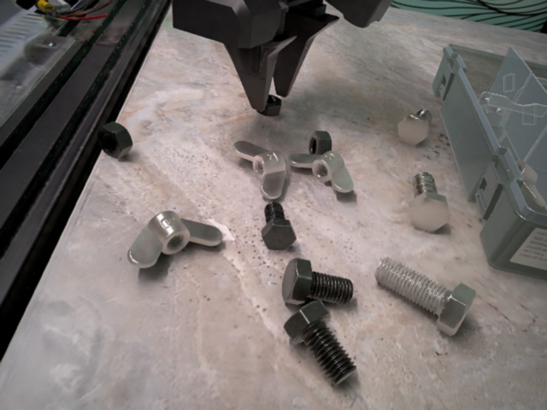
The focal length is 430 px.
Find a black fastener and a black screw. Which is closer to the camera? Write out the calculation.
Black fastener: pixel (107, 137), depth ≈ 29.4 cm
Black screw: pixel (331, 353), depth ≈ 18.9 cm
Comparison: 18.9 < 29.4
Closer: black screw
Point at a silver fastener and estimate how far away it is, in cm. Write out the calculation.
Location: (169, 233)
Opposite edges: (163, 211), (176, 251)
Apparent size = √((176 − 163)² + (251 − 211)²) = 42 px
True size ≈ 2.3 cm
Distance = focal length × true size ÷ apparent size = 430 × 2.3 ÷ 42 = 23.5 cm
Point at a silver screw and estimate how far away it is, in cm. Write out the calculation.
Location: (465, 295)
Opposite edges: (378, 266), (466, 315)
Apparent size = √((466 − 378)² + (315 − 266)²) = 101 px
True size ≈ 4.9 cm
Distance = focal length × true size ÷ apparent size = 430 × 4.9 ÷ 101 = 20.9 cm
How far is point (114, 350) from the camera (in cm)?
18.9
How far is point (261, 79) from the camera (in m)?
0.336
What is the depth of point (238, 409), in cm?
17.8
